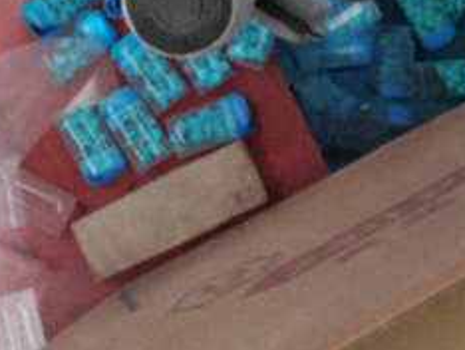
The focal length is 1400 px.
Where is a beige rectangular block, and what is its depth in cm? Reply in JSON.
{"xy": [209, 177], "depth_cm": 114.1}
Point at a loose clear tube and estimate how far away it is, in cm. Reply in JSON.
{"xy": [34, 199], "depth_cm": 114.0}
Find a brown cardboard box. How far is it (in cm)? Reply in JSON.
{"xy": [416, 211], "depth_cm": 87.0}
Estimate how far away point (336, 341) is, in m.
0.639
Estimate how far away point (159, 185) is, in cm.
113.6
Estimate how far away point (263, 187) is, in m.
1.144
